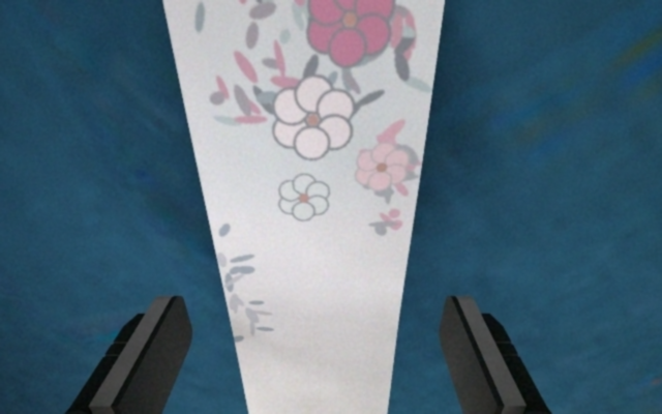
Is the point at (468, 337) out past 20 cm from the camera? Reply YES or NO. NO
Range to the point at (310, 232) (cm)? 9.9 cm
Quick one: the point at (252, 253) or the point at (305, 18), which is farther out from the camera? the point at (252, 253)
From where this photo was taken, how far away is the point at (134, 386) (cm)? 8.4 cm
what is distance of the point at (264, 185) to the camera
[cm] 9.2 cm
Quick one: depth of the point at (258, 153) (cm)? 8.8 cm
